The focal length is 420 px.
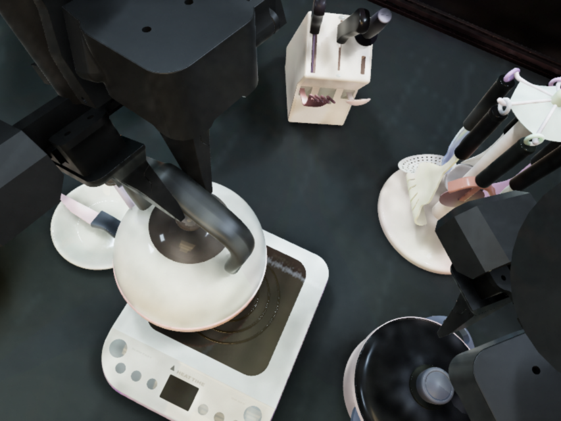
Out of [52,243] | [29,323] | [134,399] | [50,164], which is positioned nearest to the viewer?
[50,164]

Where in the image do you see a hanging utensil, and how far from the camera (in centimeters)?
(469, 186), 36.4 centimeters

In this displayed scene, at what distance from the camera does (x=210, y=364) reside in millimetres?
356

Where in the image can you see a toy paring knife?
(89, 216)

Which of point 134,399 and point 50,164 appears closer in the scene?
point 50,164

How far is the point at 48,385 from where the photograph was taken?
0.363m

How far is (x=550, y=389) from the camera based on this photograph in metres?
0.164

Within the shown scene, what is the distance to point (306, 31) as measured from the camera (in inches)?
16.50

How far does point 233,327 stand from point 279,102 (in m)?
0.290

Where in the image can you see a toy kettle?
(223, 295)

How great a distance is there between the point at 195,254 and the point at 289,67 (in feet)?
1.046

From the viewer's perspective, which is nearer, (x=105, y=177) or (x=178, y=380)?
(x=105, y=177)

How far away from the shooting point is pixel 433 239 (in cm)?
46.5

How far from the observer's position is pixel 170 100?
0.139 m

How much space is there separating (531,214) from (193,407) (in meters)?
0.308

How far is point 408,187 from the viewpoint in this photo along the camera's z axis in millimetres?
449

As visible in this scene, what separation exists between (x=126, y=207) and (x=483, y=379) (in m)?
0.370

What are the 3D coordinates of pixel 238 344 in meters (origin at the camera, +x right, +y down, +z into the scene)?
(-0.036, 0.116, 0.366)

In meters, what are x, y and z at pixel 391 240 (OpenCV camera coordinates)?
(0.122, 0.033, 0.463)

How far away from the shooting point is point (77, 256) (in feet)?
1.329
